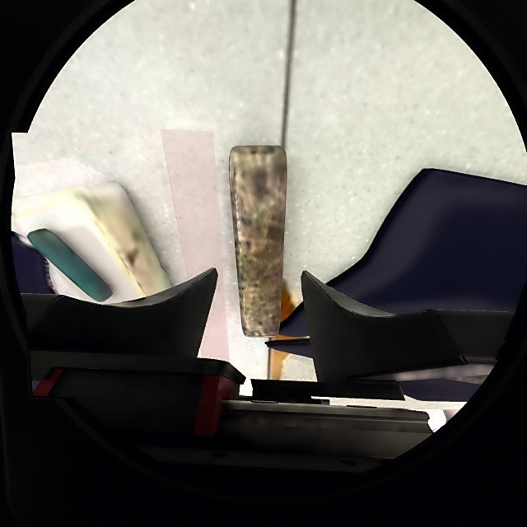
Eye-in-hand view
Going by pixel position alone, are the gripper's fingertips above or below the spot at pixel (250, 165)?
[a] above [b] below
b
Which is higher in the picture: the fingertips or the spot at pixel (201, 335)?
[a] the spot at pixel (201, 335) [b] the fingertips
b
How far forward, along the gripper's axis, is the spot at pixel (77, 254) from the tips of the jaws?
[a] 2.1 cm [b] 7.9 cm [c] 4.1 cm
a
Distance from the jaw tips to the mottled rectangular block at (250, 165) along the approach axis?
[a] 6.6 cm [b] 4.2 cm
a
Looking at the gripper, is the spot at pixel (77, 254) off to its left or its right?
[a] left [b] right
a
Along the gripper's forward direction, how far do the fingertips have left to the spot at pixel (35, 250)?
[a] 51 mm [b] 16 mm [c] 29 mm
a
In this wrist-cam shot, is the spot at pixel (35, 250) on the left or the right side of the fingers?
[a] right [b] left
b
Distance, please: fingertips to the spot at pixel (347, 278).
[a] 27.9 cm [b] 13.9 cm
b
